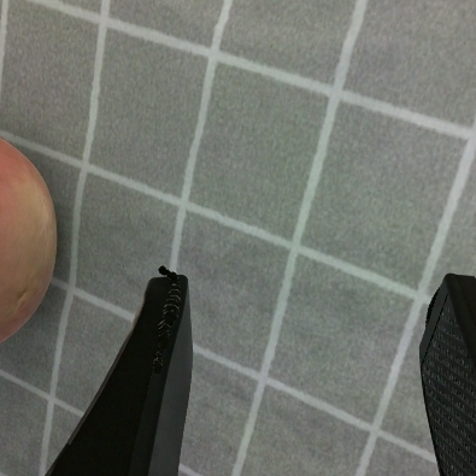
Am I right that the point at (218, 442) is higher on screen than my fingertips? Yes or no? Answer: no
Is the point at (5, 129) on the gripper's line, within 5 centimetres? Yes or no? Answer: no
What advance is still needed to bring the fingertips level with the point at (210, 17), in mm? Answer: 119
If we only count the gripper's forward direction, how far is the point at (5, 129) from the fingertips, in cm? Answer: 13.0
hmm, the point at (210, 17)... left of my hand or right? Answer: left
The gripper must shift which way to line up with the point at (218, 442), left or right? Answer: left
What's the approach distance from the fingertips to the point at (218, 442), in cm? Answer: 5.2
